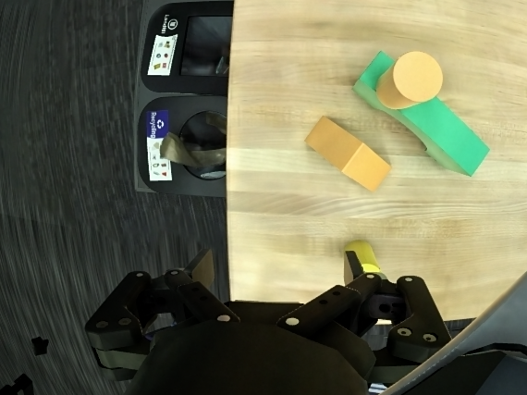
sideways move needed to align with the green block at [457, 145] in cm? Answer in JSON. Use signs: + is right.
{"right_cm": 16.9}
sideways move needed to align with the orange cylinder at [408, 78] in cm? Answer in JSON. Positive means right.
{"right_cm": 9.1}
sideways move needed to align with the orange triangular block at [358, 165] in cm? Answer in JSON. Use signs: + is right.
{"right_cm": 7.4}
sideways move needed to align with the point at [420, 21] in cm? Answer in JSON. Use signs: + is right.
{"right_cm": 16.2}
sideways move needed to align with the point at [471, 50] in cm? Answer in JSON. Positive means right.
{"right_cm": 23.2}
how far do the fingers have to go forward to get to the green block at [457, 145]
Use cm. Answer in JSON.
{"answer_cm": 8.9}
